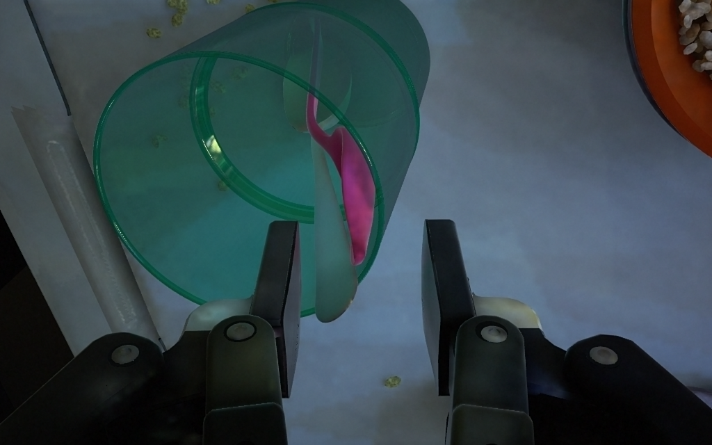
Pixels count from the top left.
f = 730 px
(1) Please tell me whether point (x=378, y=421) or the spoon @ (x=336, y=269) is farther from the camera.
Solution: That would be point (x=378, y=421).
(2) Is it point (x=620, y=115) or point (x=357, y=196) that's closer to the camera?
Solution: Point (x=357, y=196) is the nearer one.
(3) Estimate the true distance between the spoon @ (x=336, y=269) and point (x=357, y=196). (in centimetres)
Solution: They're about 2.9 cm apart.
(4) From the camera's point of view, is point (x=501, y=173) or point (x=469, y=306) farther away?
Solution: Point (x=501, y=173) is farther.
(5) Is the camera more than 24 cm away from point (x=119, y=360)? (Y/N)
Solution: N
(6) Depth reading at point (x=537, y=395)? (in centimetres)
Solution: That's 12.4 cm.
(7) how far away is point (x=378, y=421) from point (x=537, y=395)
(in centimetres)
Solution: I get 32.6 cm.
